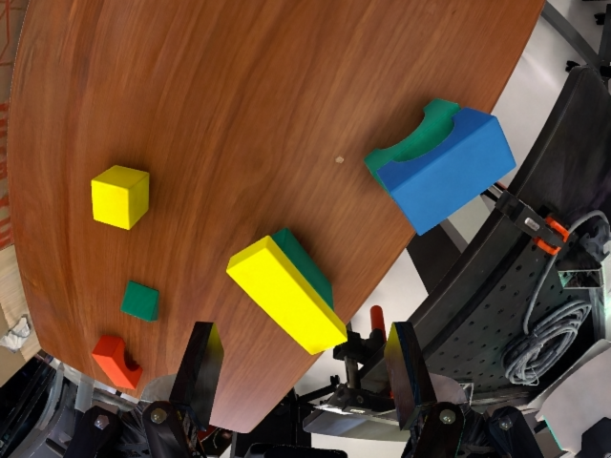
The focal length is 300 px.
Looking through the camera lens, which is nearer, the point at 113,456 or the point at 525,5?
the point at 113,456

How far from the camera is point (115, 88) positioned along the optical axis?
15.2 cm

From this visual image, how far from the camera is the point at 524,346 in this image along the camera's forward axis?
0.280m

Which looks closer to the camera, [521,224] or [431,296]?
[521,224]

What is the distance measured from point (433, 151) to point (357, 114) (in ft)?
0.194

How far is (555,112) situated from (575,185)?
7.7 cm

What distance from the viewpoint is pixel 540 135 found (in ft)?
0.660

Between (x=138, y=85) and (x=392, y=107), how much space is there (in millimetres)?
154

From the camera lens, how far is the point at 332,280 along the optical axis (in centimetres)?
22.3

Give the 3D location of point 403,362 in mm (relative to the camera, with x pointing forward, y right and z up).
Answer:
(91, 33, -44)

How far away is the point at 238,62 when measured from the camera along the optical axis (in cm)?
14.9

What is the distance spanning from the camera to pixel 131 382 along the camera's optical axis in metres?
0.264

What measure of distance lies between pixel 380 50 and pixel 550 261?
255 millimetres

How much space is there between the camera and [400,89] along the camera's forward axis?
156 millimetres

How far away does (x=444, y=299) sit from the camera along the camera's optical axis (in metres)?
0.272

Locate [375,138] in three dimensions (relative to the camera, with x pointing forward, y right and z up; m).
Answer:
(0.171, 0.042, 0.054)

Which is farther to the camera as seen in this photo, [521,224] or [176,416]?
[521,224]
